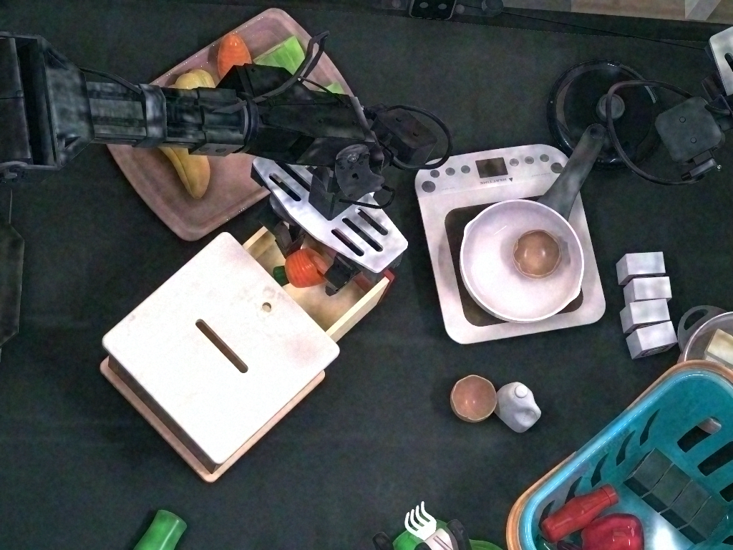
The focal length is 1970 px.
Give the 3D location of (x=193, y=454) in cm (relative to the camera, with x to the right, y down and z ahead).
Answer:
(-15.4, 16.0, 176.2)

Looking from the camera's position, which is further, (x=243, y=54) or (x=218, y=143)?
(x=243, y=54)

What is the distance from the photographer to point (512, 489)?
1.81 m

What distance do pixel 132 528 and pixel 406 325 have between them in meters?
0.32

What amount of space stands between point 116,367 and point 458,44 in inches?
18.42

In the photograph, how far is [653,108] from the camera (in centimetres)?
191.2

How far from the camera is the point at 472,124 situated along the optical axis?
1.90 metres

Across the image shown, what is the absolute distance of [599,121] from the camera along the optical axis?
189.8 cm

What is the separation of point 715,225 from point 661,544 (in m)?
0.32

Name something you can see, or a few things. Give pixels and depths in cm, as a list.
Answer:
- orange toy food (296, 271): 172.6 cm
- brown eggshell (534, 250): 182.6 cm
- red bottle (579, 510): 177.0 cm
- white pan (500, 299): 181.4 cm
- small white toy jug (515, 399): 176.7 cm

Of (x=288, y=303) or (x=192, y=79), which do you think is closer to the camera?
(x=288, y=303)

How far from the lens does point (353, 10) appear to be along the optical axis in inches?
75.33

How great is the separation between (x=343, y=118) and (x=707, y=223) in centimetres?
51.2

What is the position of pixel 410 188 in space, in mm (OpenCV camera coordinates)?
(42, -82, 1871)

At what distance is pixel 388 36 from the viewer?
1.91 m

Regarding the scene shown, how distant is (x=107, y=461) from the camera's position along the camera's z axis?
176.3cm

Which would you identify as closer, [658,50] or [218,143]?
[218,143]

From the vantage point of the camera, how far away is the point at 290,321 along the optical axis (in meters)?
1.71
